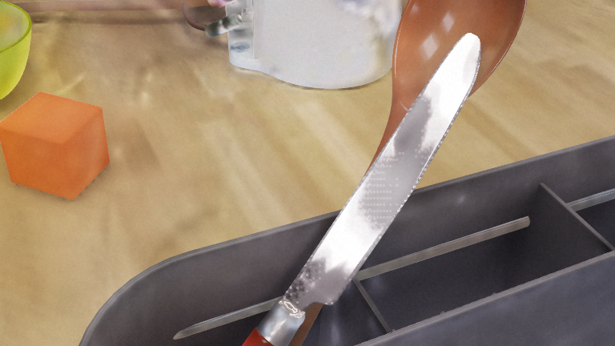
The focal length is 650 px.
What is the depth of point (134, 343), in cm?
21.1
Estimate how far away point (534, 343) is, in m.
0.249
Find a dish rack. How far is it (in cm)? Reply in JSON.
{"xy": [404, 259], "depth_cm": 26.3}
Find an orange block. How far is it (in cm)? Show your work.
Pixel: (42, 129)
Endpoints: (42, 191), (66, 97)
Span in the image = √((66 - 42)² + (191 - 97)²) = 97 px
True span ≈ 6.8 cm
Distance from the camera = focal length × true span / span in the image = 650 × 6.8 / 97 = 45.6 cm
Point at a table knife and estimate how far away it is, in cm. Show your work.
Pixel: (447, 94)
Endpoints: (356, 188), (395, 216)
Span in the image = √((395 - 356)² + (216 - 188)²) = 48 px
True span ≈ 1.6 cm
Distance from the camera = focal length × true span / span in the image = 650 × 1.6 / 48 = 21.7 cm
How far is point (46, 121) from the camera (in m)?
0.442
